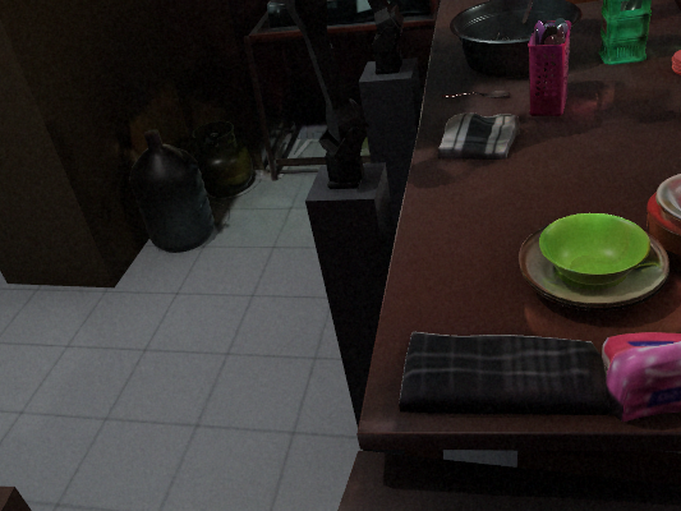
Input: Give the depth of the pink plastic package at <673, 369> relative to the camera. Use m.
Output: 0.76
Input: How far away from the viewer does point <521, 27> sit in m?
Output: 1.78
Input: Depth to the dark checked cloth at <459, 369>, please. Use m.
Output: 0.88
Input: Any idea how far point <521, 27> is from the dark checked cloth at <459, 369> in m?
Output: 1.22
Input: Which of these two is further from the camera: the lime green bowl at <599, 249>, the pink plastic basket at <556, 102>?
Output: pink plastic basket
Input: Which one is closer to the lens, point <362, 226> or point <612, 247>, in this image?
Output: point <612, 247>
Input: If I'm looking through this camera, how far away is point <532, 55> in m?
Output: 1.37
